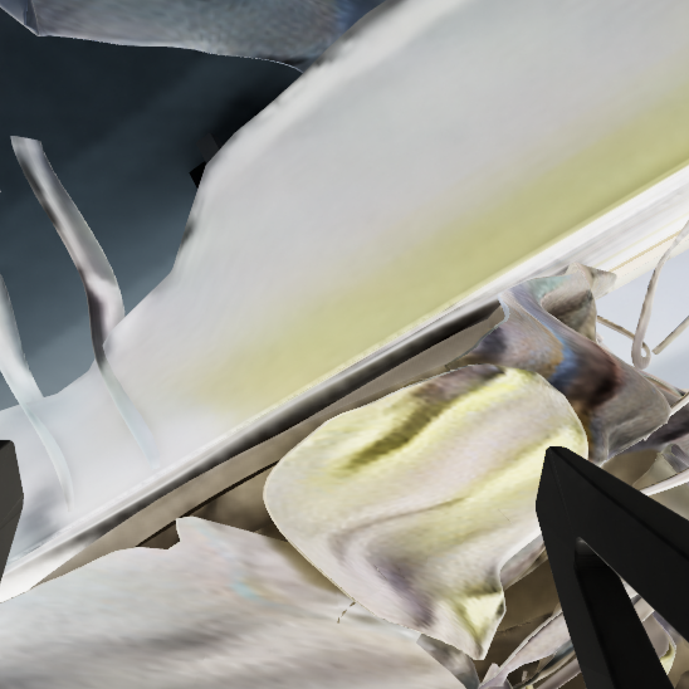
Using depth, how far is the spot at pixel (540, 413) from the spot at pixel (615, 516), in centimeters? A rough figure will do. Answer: Roughly 23 cm in a straight line.
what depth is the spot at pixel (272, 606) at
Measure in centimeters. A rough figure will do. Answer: About 35 cm.
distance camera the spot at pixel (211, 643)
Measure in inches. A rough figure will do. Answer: 14 in, roughly.
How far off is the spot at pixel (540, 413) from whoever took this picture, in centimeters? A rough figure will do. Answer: Approximately 32 cm.
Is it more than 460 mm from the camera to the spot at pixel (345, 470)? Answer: No.
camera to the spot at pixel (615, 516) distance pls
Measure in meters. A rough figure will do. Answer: Around 0.10 m.
